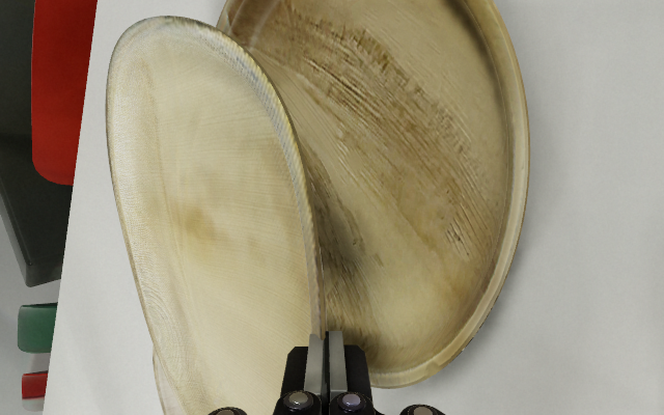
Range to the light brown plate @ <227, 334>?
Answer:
about 32.5 centimeters
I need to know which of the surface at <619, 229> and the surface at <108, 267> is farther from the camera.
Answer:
the surface at <108, 267>
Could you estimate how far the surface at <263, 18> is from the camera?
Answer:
about 33.0 centimeters
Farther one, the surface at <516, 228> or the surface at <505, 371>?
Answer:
the surface at <505, 371>
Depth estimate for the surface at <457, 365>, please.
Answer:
about 29.2 centimeters
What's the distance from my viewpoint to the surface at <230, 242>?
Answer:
about 29.3 centimeters
